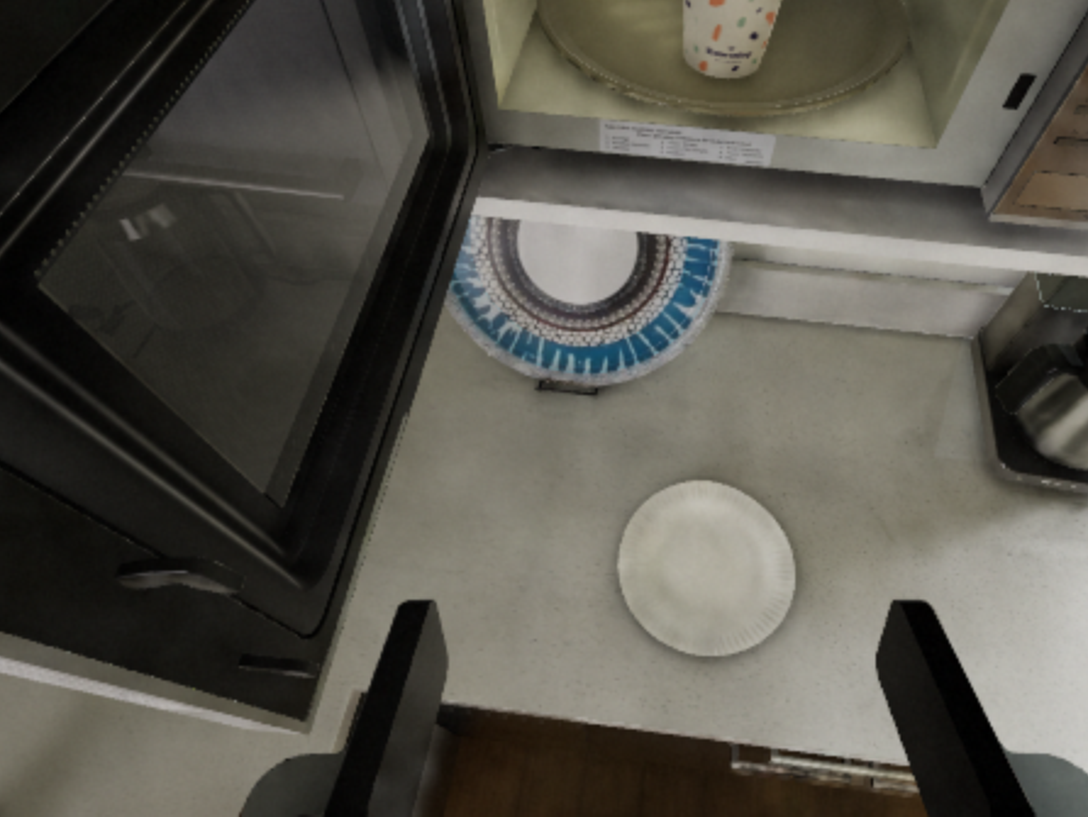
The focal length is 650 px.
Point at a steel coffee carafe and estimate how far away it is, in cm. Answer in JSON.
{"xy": [1059, 388], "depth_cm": 85.2}
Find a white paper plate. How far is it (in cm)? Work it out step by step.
Location: (696, 601)
Edges: (641, 506), (769, 633)
Span in pixels = √((769 - 641)² + (633 - 506)²) = 180 px
True span ≈ 22.5 cm
Depth = focal length · true span / span in pixels = 650 · 22.5 / 180 = 81.2 cm
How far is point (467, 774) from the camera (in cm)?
150.0
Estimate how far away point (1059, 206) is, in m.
0.451
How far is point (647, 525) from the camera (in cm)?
87.6
